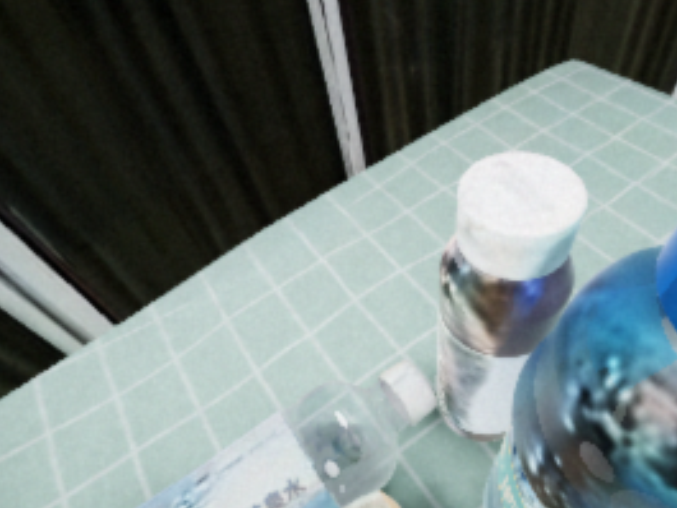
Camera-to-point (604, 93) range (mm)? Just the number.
406
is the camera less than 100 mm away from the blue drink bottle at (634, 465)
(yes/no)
Yes.
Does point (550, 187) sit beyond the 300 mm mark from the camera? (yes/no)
No.
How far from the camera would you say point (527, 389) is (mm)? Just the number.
107
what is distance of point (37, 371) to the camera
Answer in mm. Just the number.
653
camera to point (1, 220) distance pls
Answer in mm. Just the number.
538
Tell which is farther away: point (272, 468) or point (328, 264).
point (328, 264)
